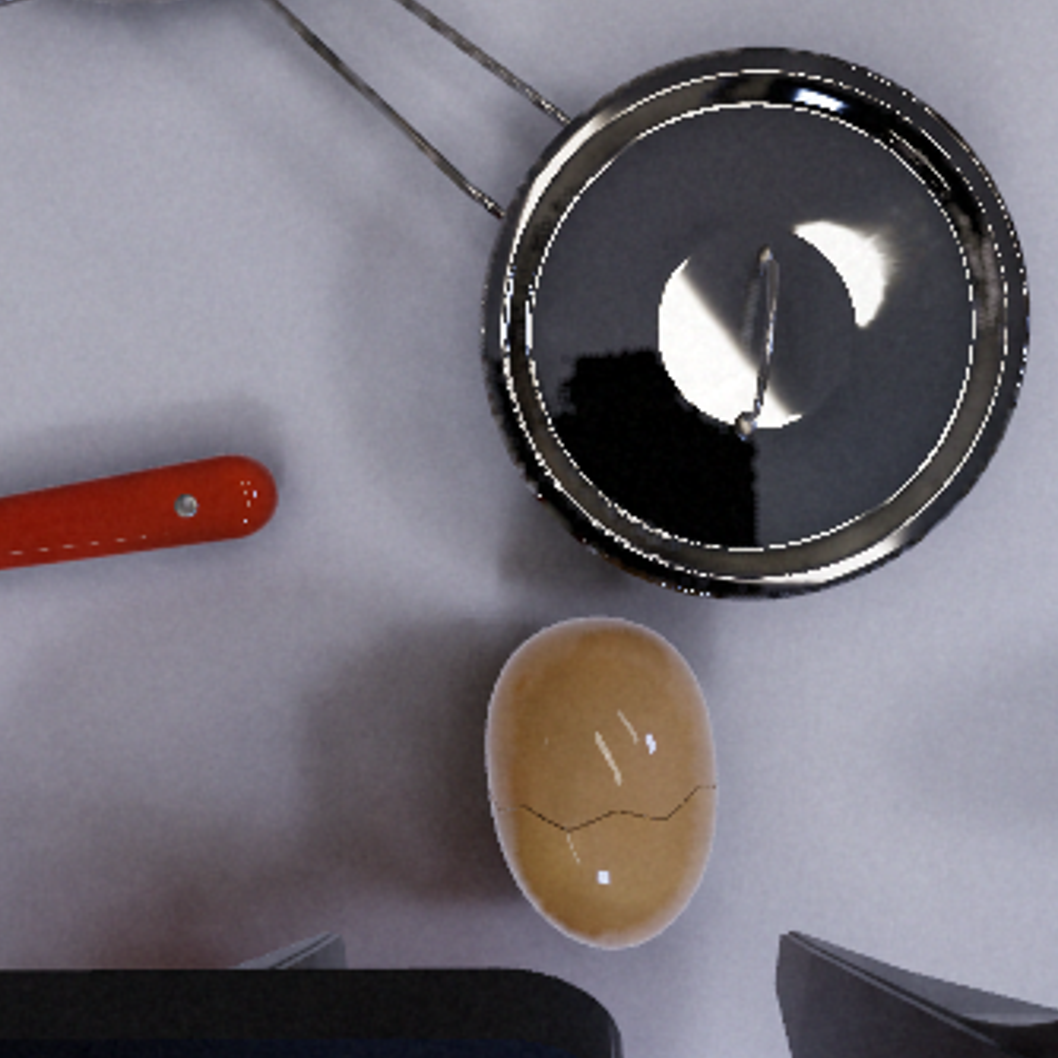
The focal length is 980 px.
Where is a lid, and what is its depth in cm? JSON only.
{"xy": [717, 239], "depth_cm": 17.7}
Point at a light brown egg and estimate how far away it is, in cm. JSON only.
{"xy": [609, 860], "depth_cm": 17.0}
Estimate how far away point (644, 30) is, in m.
0.202
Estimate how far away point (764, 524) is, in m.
0.184
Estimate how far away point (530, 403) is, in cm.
18.2
